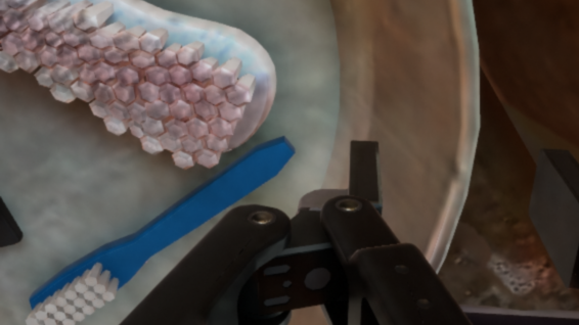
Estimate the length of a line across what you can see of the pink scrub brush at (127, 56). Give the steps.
Real size: about 4.9 cm
Opposite edges: (103, 118), (148, 3)
Size in pixels = sqrt((148 - 103)^2 + (118 - 3)^2) = 123 px
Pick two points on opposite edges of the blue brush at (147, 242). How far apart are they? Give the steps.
Real size: about 15.2 cm
Opposite edges: (27, 324), (292, 145)
Size in pixels = sqrt((292 - 27)^2 + (324 - 145)^2) = 320 px
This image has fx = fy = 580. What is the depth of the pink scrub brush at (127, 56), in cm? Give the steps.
Distance from the camera = focal length * real size / size in pixels = 580 * 4.9 / 123 = 23.1 cm
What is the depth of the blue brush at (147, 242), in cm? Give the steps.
Distance from the camera = focal length * real size / size in pixels = 580 * 15.2 / 320 = 27.6 cm
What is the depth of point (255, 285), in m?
0.122
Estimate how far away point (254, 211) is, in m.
0.124
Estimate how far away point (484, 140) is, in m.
0.280
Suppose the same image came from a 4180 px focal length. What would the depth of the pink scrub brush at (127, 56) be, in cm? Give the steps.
Distance from the camera = focal length * real size / size in pixels = 4180 * 4.9 / 123 = 166.5 cm
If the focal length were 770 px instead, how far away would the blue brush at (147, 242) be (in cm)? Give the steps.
Distance from the camera = focal length * real size / size in pixels = 770 * 15.2 / 320 = 36.6 cm
